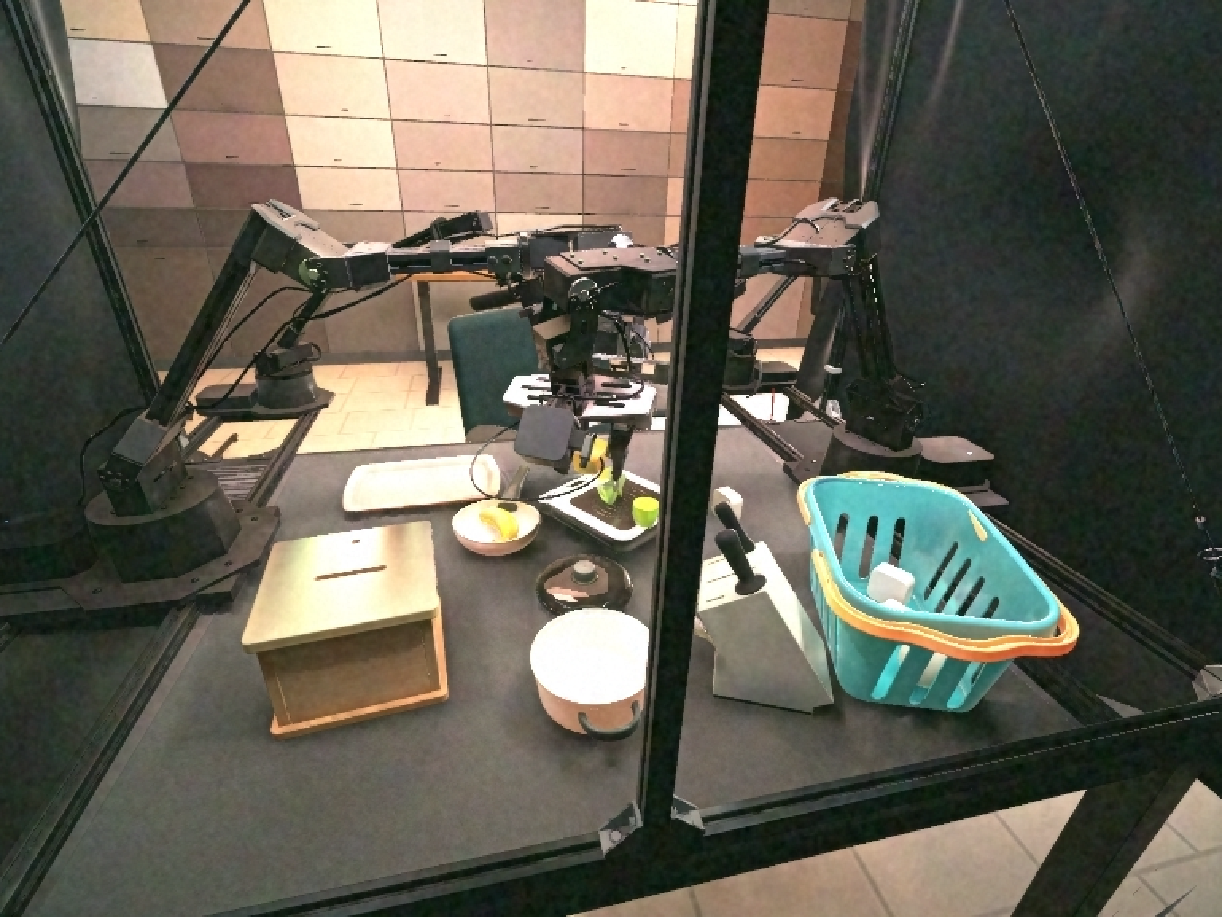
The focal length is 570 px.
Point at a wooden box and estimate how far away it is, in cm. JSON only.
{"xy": [363, 663], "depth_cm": 49.3}
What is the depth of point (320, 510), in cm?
83.0
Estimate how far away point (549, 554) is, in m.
0.75
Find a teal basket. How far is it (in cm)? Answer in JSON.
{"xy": [850, 621], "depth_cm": 46.9}
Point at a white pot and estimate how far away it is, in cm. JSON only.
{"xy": [592, 674], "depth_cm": 56.4}
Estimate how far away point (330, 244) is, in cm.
58.2
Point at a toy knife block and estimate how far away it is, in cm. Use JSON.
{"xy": [794, 664], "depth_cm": 50.7}
